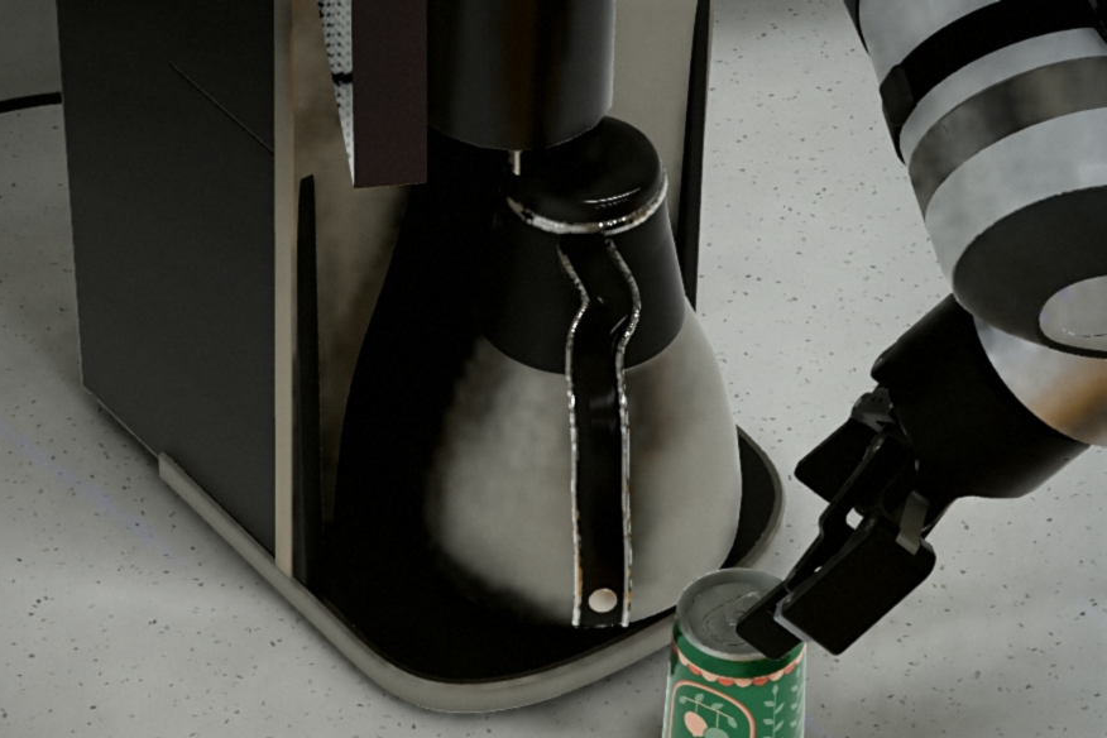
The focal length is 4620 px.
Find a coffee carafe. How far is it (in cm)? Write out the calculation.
Location: (574, 353)
Edge pixels: (420, 407), (732, 414)
Apparent size = sqrt((732 - 420)^2 + (414 - 407)^2) = 312 px
Physical size ≈ 12.8 cm
Distance from the camera = focal length * physical size / apparent size = 4620 * 12.8 / 312 = 189.5 cm
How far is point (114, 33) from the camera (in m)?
1.864
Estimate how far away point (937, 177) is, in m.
1.527
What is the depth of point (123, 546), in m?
1.974
